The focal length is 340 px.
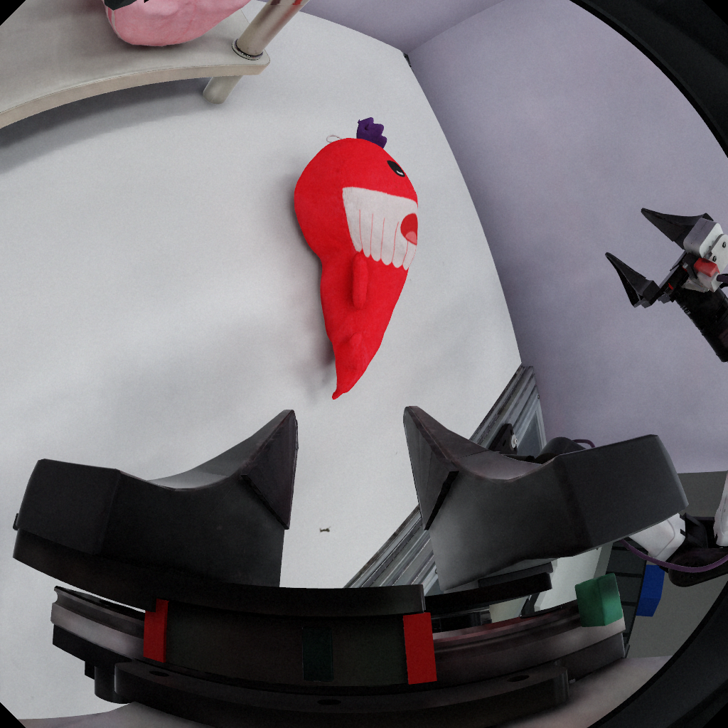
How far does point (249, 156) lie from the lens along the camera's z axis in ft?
0.859

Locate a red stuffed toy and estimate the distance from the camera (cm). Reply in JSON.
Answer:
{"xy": [340, 208], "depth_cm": 23.7}

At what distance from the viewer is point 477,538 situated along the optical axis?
66 millimetres

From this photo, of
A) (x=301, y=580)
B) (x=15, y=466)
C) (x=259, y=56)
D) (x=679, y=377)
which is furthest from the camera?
(x=679, y=377)

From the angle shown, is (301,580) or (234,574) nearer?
(234,574)

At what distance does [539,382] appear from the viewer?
71.3 cm

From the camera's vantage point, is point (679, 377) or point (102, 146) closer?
point (102, 146)

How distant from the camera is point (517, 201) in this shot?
1.882 ft

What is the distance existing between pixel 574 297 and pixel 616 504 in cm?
69.0

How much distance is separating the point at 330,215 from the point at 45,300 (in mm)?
214

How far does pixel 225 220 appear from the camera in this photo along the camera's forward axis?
245 mm

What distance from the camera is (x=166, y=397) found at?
8.15 inches

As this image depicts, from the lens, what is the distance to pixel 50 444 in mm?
145

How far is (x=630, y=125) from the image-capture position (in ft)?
1.177

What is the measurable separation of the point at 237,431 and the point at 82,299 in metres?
0.149

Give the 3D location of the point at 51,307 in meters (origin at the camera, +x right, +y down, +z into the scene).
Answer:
(-0.199, -0.036, 0.152)

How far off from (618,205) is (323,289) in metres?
0.559

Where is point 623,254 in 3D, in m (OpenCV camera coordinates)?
(0.478, -0.202, 0.480)
